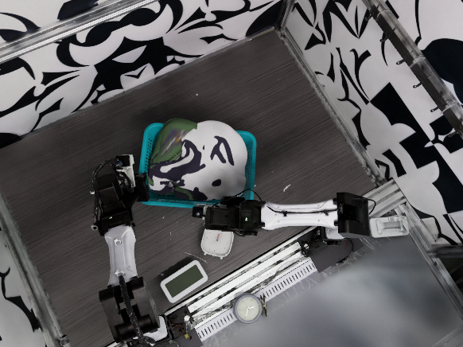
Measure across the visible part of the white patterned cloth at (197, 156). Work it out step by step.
Real size ≈ 22.0 cm
Edges: (197, 129), (197, 200)
Size in the image = 200 − 129 = 71 px
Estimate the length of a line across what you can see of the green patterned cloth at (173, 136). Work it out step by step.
Real size ≈ 15.8 cm
Edges: (158, 162), (184, 119)
Size in the image = √((184 − 158)² + (162 − 119)²) = 50 px
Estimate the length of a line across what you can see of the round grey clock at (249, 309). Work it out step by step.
Real size ≈ 8.7 cm
Edges: (249, 293), (249, 323)
Size in the image = 323 − 293 = 30 px
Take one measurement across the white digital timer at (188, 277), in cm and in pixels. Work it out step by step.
Real size ≈ 13.1 cm
Edges: (165, 293), (202, 268)
Size in the image = √((202 − 165)² + (293 − 268)²) = 45 px
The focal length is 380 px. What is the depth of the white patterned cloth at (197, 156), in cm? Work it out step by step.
Depth = focal length × real size / size in the image = 380 × 22.0 / 71 = 117.7 cm
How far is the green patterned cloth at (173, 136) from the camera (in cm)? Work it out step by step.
Depth = focal length × real size / size in the image = 380 × 15.8 / 50 = 120.1 cm
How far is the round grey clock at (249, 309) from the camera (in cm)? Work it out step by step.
Depth = focal length × real size / size in the image = 380 × 8.7 / 30 = 110.2 cm
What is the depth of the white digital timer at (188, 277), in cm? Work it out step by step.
Depth = focal length × real size / size in the image = 380 × 13.1 / 45 = 110.6 cm
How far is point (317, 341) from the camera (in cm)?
119.3
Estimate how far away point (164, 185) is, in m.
1.195
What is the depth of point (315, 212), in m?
0.859
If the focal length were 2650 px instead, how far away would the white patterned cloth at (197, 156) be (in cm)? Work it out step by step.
Depth = focal length × real size / size in the image = 2650 × 22.0 / 71 = 821.1 cm
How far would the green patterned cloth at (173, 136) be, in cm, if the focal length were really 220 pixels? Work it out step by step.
Depth = focal length × real size / size in the image = 220 × 15.8 / 50 = 69.5 cm
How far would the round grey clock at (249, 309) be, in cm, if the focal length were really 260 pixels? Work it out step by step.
Depth = focal length × real size / size in the image = 260 × 8.7 / 30 = 75.4 cm
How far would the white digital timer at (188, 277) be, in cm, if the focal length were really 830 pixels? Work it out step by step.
Depth = focal length × real size / size in the image = 830 × 13.1 / 45 = 241.6 cm
